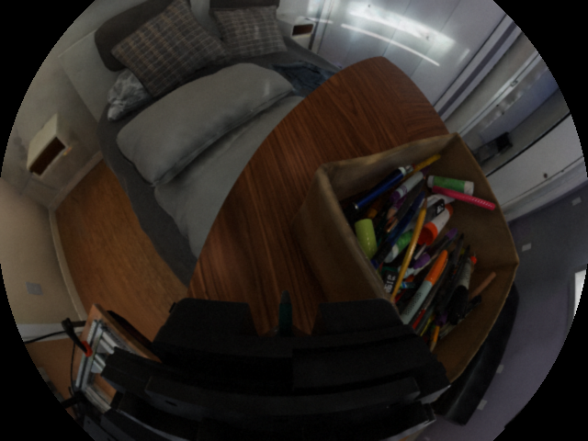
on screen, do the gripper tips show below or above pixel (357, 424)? Above
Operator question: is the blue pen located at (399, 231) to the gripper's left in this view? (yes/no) No
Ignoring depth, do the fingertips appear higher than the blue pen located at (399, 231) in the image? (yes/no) No
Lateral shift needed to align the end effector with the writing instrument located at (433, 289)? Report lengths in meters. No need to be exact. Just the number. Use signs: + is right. 0.16
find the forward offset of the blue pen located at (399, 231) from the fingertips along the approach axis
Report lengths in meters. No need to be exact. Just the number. 0.05
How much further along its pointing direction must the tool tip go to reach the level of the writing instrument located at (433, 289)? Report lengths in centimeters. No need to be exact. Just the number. 3
